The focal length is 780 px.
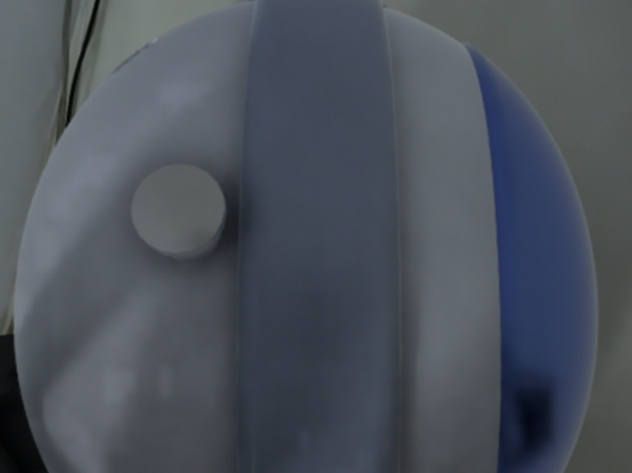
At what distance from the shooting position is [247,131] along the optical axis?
0.09m

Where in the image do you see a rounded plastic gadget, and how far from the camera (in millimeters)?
[249, 194], 85 millimeters

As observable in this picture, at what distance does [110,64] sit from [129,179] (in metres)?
0.51

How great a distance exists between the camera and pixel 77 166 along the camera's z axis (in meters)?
0.10

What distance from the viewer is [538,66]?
24.8 cm

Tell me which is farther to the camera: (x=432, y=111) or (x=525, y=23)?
(x=525, y=23)

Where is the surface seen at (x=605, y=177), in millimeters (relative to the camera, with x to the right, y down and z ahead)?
(82, -17, 220)

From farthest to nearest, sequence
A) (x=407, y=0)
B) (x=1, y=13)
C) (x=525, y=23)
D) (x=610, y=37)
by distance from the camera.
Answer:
(x=1, y=13) > (x=407, y=0) > (x=525, y=23) > (x=610, y=37)

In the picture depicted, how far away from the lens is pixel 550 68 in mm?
243

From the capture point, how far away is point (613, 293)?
21.2cm

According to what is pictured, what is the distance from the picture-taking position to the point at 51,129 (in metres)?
0.66

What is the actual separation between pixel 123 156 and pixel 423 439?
49 millimetres

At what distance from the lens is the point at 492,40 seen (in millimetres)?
266

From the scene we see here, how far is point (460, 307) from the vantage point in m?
0.09

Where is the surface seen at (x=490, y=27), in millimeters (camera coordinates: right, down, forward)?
(60, -71, 268)

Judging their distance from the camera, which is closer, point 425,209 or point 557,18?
point 425,209

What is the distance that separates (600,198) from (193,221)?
0.17 m
